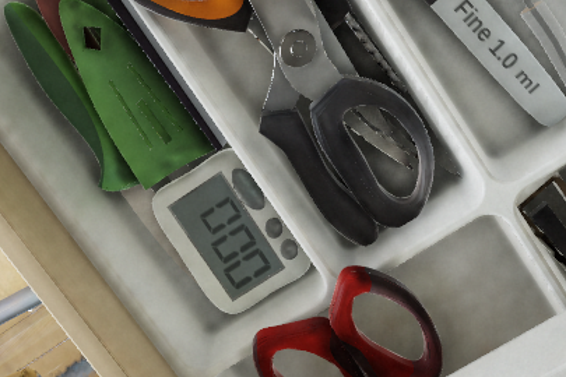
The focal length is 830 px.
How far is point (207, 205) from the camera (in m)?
0.45
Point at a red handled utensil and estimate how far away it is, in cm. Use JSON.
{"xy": [355, 355], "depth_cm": 42.6}
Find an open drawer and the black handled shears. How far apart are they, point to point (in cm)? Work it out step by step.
Open drawer: at (24, 210), depth ≈ 40.2 cm
Black handled shears: at (333, 97), depth ≈ 40.6 cm
Gap in the image plane ≈ 16.0 cm
Depth gap = 40.6 - 40.2 = 0.4 cm
Straight-line distance = sqrt(gap in the image plane^2 + depth gap^2) = sqrt(16.0^2 + 0.4^2) = 16.0 cm
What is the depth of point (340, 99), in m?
0.41
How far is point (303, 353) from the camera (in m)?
0.48
